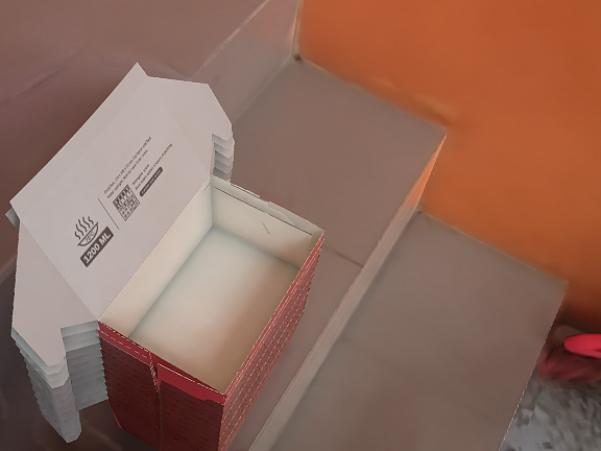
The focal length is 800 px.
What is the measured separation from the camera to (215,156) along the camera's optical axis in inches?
29.55

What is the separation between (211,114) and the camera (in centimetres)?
72.7

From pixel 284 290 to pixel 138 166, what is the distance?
0.600 ft

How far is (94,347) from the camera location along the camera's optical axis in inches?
25.72

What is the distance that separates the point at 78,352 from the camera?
0.64 meters

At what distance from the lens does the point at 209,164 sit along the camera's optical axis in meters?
0.72

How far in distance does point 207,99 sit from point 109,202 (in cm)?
15.1

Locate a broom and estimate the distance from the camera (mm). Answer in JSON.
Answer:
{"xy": [597, 366], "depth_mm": 1100}

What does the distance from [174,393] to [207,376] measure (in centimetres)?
4.2

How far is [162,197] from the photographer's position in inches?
26.57

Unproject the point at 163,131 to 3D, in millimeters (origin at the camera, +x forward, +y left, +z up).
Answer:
(677, 117, 81)

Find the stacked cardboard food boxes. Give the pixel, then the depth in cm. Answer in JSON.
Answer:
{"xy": [166, 397], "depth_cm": 66.1}

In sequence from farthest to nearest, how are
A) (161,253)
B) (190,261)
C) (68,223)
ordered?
(190,261), (161,253), (68,223)

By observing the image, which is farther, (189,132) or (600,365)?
(600,365)

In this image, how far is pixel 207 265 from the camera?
0.74m

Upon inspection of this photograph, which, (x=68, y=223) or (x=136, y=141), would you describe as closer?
(x=68, y=223)

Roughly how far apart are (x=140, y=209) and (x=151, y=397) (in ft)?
0.53

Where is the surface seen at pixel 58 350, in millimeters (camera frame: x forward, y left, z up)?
(585, 179, -92)

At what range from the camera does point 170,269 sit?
72.1 cm
